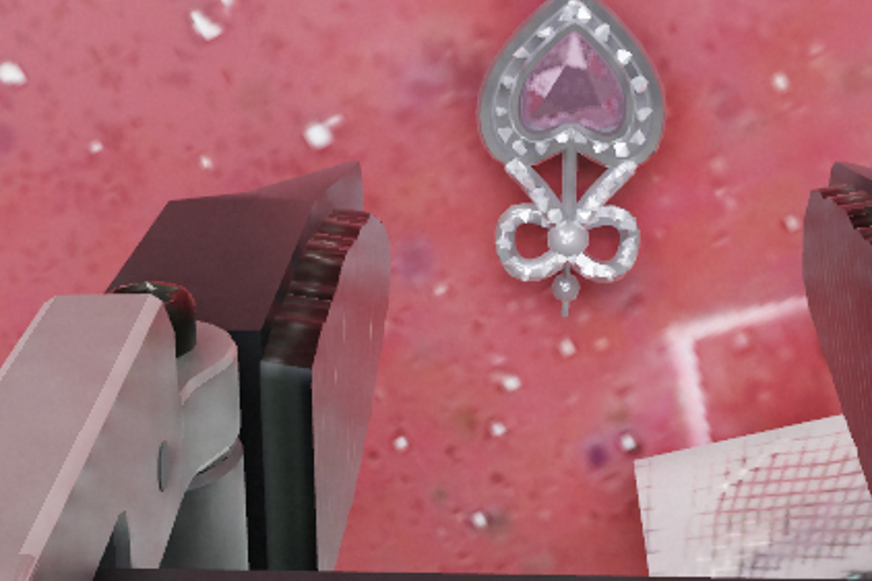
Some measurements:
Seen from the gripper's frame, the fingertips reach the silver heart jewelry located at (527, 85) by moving 0.7cm left, 0.5cm up and 2.3cm forward.
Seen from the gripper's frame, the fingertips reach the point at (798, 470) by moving 2.4cm right, 3.7cm down and 1.6cm forward.
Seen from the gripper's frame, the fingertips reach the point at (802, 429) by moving 2.6cm right, 3.7cm down and 2.6cm forward.
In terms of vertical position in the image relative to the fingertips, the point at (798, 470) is further down.
